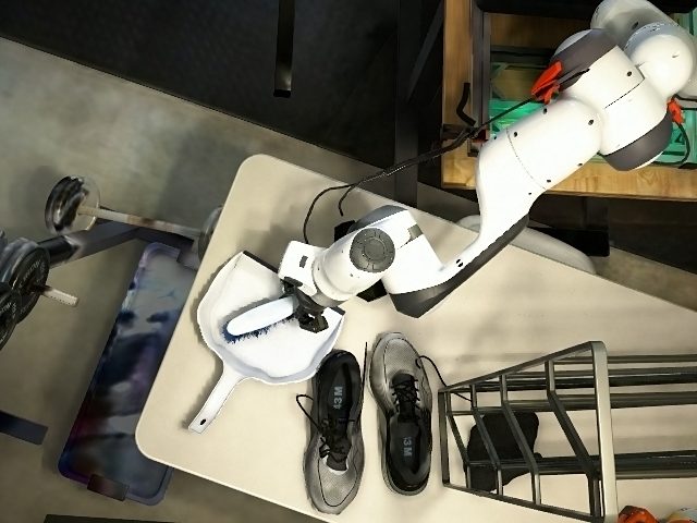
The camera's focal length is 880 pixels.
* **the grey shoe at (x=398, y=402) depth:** 5 ft.
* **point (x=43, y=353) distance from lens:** 8 ft.
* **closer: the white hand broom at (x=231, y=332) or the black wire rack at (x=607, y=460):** The black wire rack.
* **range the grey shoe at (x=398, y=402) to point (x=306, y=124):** 4 ft.
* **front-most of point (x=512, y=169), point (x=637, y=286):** Point (x=512, y=169).
